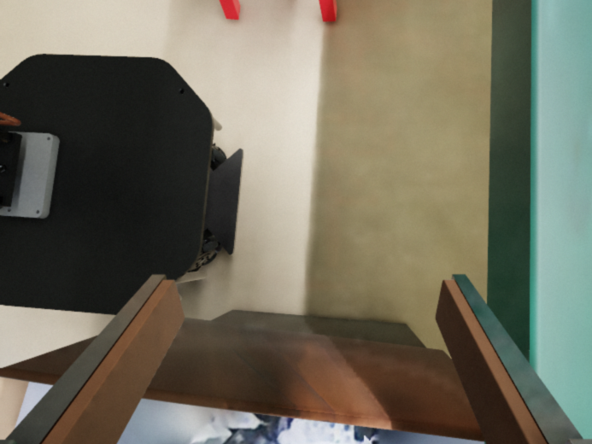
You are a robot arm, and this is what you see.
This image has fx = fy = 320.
side shift to align with the spot at (251, 363)	left 92 millimetres
end effector advance needed to reach the spot at (194, 423)	125 millimetres
the spot at (549, 85) from fingertips, gripper axes	right 120 millimetres, up 50 millimetres and forward 106 millimetres
lateral move to align with the spot at (194, 423)	left 131 millimetres
